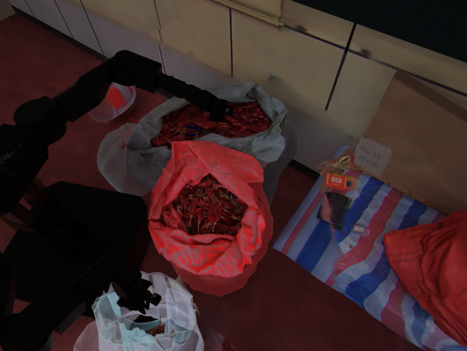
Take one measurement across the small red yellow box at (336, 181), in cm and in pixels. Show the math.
Physical size ≈ 9.2 cm
Edges: (325, 179), (346, 184)
Size in pixels = √((346 - 325)² + (184 - 179)²) = 22 px
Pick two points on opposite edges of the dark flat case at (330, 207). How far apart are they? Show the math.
Physical size ≈ 10.1 cm
Edges: (321, 204), (344, 212)
Size in pixels = √((344 - 321)² + (212 - 204)²) = 24 px
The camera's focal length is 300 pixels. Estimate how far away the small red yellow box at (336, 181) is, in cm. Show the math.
Depth = focal length × physical size / size in pixels = 300 × 9.2 / 22 = 125.5 cm
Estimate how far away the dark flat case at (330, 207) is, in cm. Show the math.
Depth = focal length × physical size / size in pixels = 300 × 10.1 / 24 = 126.2 cm
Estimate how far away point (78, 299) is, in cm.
75.2
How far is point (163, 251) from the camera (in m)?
1.14
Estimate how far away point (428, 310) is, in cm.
96.5
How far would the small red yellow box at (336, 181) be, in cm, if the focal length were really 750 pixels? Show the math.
Depth = focal length × physical size / size in pixels = 750 × 9.2 / 22 = 313.6 cm
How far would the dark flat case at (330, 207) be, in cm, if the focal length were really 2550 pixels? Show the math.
Depth = focal length × physical size / size in pixels = 2550 × 10.1 / 24 = 1073.1 cm
